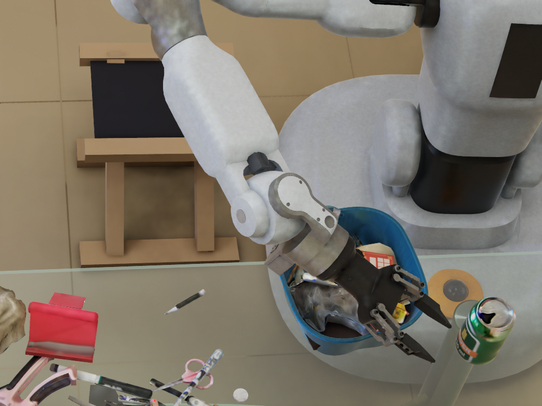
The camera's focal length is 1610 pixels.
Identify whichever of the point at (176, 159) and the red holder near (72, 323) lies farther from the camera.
point at (176, 159)
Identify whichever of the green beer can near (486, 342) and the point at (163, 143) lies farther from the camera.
point at (163, 143)
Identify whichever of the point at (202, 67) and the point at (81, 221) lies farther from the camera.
point at (81, 221)
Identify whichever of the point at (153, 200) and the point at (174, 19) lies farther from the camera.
point at (153, 200)
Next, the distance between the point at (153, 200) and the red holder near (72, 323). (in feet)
2.3
